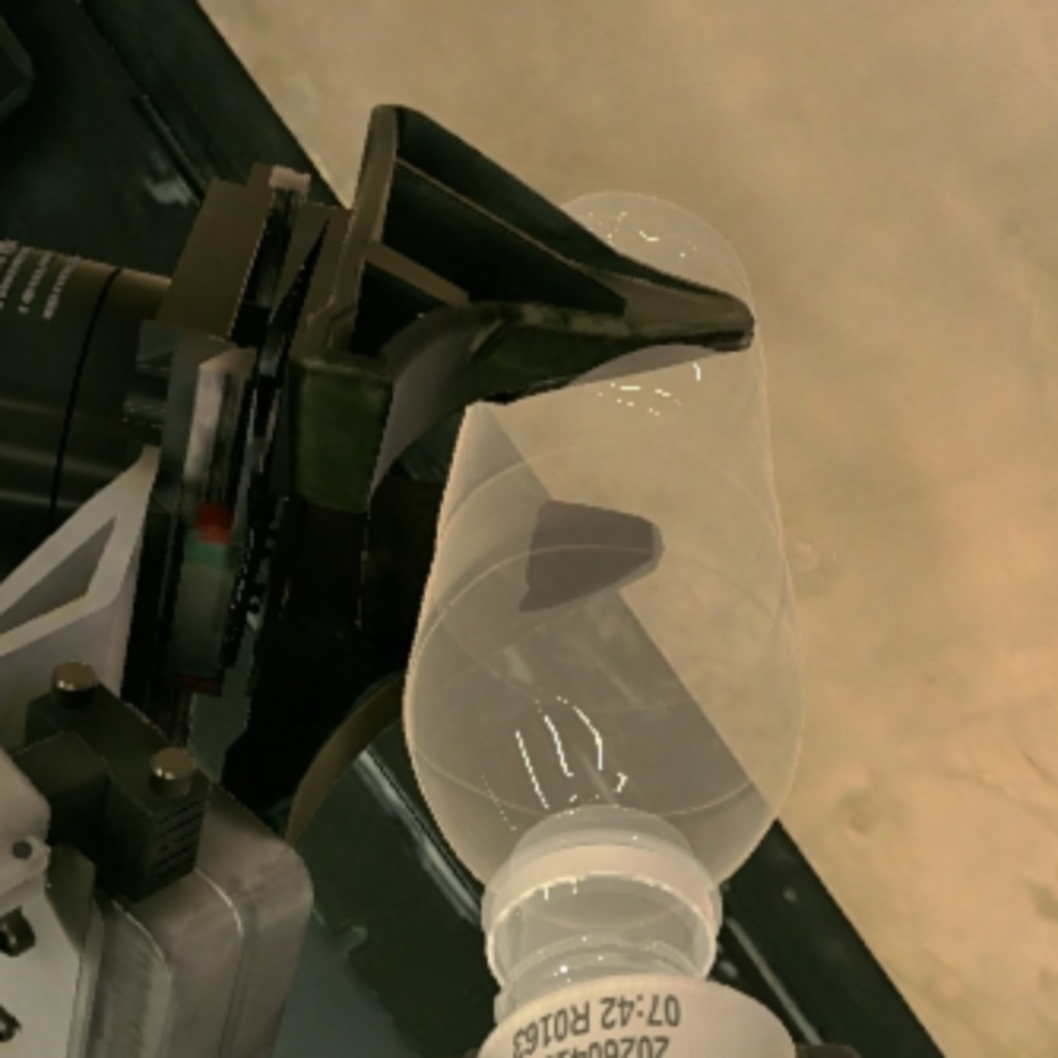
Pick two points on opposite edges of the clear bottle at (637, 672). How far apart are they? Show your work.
Physical span ≈ 6.2 cm
Opposite edges: (402, 703), (801, 652)
Span in the image = sqrt((801 - 402)^2 + (703 - 652)^2) = 402 px
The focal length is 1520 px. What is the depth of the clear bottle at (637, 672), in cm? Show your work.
Distance = focal length * physical span / span in the image = 1520 * 6.2 / 402 = 23.4 cm
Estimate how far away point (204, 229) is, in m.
0.248
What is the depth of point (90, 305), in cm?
23.6
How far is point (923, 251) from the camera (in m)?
0.401
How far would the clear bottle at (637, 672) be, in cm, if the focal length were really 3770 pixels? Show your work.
Distance = focal length * physical span / span in the image = 3770 * 6.2 / 402 = 58.1 cm
